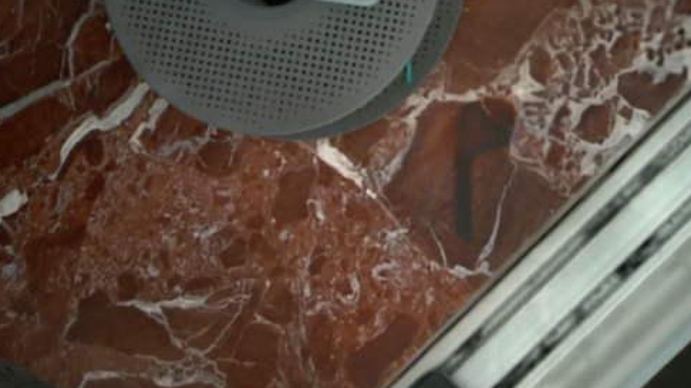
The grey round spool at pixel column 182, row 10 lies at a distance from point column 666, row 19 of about 0.27 metres.
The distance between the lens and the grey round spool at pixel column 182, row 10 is 1.55 metres.
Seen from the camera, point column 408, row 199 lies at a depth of 1.59 metres.
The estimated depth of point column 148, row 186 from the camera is 1.63 metres.
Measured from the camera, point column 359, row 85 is 1.53 metres away.
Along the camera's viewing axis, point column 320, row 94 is 1.53 metres out.
